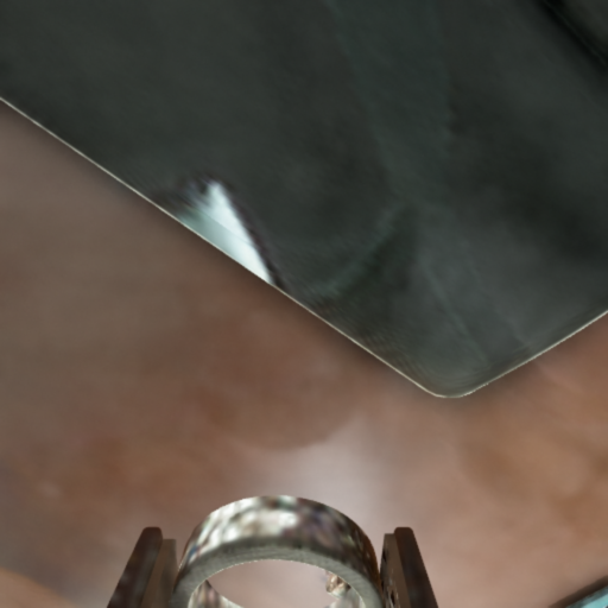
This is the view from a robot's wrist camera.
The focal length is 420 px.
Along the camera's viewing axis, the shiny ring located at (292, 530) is eight centimetres out.
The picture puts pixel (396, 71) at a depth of seven centimetres.
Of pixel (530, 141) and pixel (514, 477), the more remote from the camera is pixel (514, 477).
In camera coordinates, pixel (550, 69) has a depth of six centimetres.
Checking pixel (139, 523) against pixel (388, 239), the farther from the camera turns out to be pixel (139, 523).
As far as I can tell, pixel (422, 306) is nine centimetres from the camera.
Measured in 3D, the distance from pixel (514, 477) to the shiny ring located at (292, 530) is eight centimetres.
